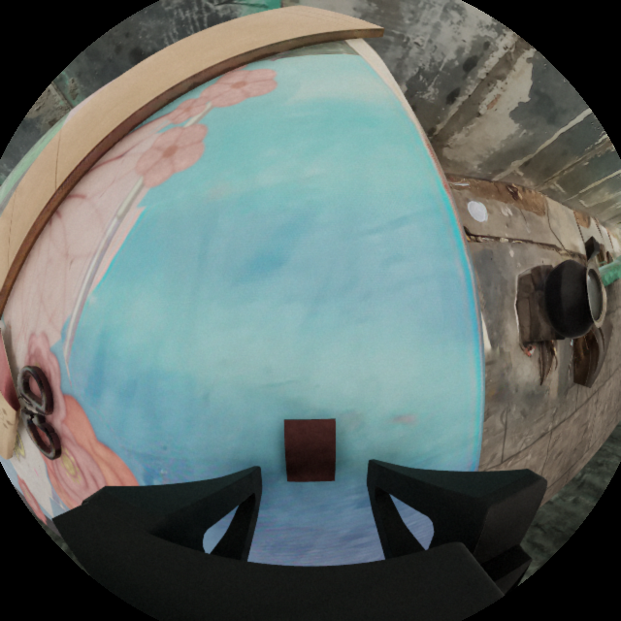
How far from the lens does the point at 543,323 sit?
2.574 ft

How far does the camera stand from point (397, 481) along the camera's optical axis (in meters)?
0.058

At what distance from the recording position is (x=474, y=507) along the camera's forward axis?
0.025 metres

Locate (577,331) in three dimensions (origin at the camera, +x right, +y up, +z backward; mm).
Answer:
(1187, -93, -567)

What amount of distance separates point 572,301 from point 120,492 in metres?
1.257

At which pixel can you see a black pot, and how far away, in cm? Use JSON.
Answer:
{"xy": [555, 305], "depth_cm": 64.0}

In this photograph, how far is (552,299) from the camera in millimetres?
656

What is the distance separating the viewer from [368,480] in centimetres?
8.7

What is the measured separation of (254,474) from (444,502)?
0.238ft

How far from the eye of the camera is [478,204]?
37.00 inches

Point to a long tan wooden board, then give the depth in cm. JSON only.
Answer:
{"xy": [210, 62], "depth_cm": 11.6}

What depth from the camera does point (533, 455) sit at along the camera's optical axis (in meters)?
0.812

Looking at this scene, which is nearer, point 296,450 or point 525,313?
point 296,450

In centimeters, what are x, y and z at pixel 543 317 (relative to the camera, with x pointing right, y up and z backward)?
(115.3, -3.6, -77.2)

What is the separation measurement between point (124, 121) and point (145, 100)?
0.026 meters

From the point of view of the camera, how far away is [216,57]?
11.7 cm

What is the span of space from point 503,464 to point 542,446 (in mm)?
422

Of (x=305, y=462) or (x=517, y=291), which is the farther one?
(x=517, y=291)

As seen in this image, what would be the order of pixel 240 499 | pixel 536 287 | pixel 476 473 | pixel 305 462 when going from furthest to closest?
pixel 536 287
pixel 305 462
pixel 240 499
pixel 476 473
